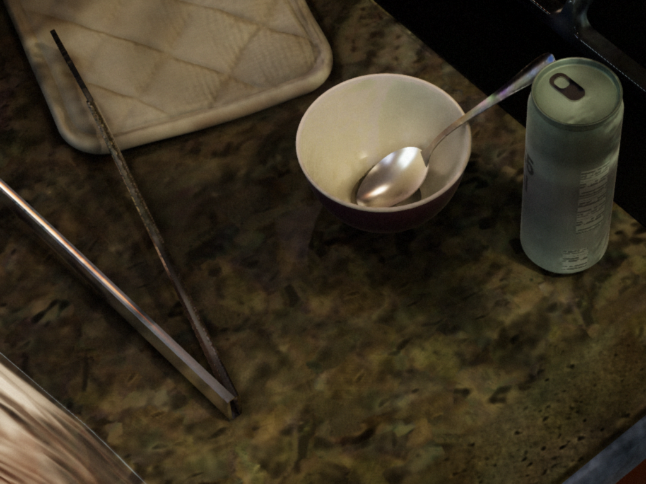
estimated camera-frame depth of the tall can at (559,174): 115.0 cm
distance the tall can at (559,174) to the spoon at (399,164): 15.3 cm
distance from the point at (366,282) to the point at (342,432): 11.3 cm
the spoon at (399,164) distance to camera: 127.3 cm
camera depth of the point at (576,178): 115.0 cm
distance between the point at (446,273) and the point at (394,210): 7.2 cm
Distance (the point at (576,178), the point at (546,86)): 5.9 cm
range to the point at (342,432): 117.9 cm
